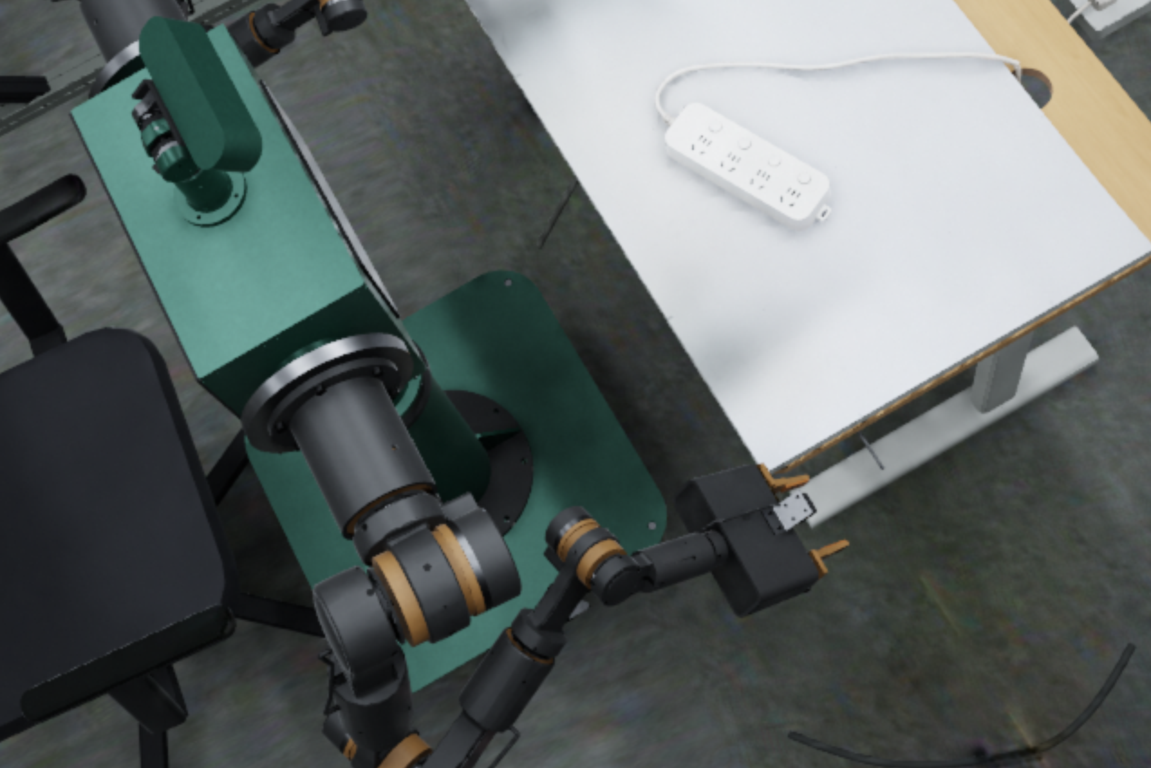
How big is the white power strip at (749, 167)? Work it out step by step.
Real size ≈ 23.4 cm
Opposite edges: (663, 118), (831, 214)
Apparent size = √((831 - 663)² + (214 - 118)²) = 193 px
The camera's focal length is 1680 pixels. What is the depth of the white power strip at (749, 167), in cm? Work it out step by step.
Distance from the camera = focal length · real size / apparent size = 1680 · 23.4 / 193 = 203.7 cm
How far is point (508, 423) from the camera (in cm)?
243.4
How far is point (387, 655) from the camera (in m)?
1.418
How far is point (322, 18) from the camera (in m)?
2.002
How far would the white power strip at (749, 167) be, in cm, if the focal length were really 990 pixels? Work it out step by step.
Distance from the camera = focal length · real size / apparent size = 990 · 23.4 / 193 = 120.0 cm
